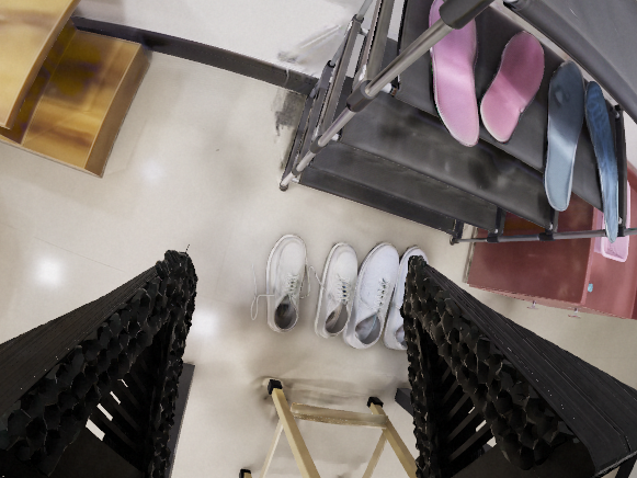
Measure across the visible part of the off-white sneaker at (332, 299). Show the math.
Actual size ≈ 22.8 cm
Edge pixels: (332, 246), (332, 337)
Size in the image = 337 − 246 = 91 px
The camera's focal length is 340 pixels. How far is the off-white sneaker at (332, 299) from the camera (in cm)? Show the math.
Depth = focal length × actual size ÷ size in the image = 340 × 22.8 ÷ 91 = 85.2 cm
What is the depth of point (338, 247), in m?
0.858
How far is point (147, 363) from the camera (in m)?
0.078
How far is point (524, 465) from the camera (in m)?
0.033
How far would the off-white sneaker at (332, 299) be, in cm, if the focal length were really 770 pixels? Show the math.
Depth = focal length × actual size ÷ size in the image = 770 × 22.8 ÷ 91 = 192.9 cm
